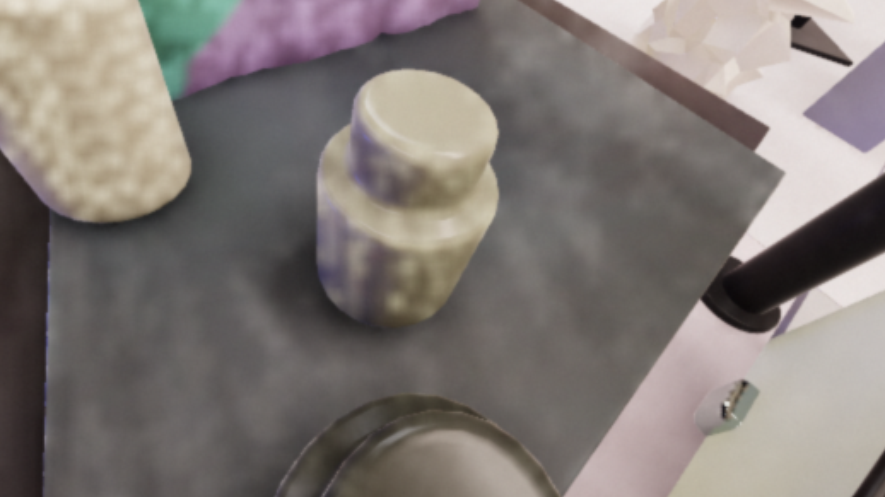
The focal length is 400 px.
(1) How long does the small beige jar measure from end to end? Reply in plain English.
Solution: It measures roughly 1.8 inches.
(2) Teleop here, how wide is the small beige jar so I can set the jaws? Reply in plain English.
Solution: Probably around 1.1 inches.
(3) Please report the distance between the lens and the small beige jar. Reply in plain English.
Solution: Somewhere near 2.2 inches.
